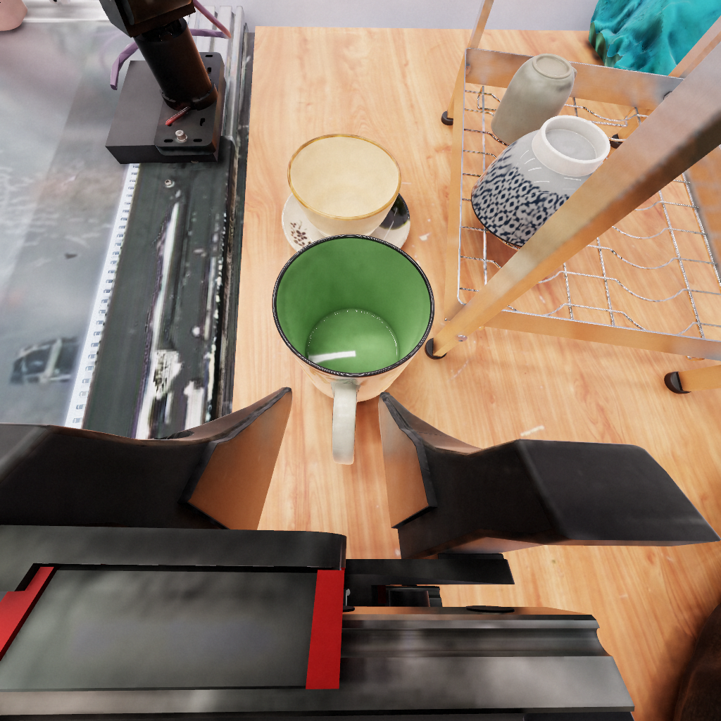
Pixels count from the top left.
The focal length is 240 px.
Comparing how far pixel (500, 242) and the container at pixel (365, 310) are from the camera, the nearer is the container at pixel (365, 310).
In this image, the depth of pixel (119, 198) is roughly 303 mm.
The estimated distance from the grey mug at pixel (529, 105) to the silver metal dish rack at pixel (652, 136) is 281 mm.
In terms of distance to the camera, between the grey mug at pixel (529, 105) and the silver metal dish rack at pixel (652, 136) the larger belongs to the grey mug.
